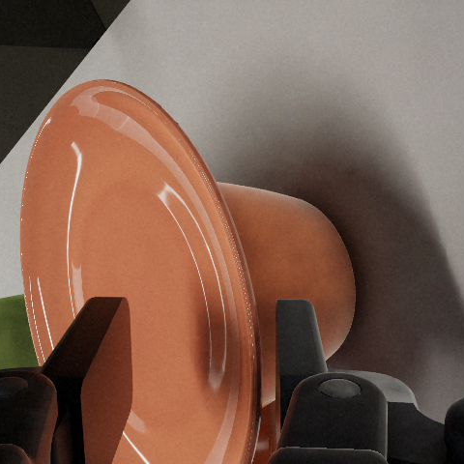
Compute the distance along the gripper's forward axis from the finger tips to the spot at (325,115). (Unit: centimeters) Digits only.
4.7
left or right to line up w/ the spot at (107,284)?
left
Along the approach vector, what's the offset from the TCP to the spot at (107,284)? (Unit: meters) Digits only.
0.038
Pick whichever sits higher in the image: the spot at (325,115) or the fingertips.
the spot at (325,115)
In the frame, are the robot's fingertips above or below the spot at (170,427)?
above
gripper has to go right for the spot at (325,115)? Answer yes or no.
yes
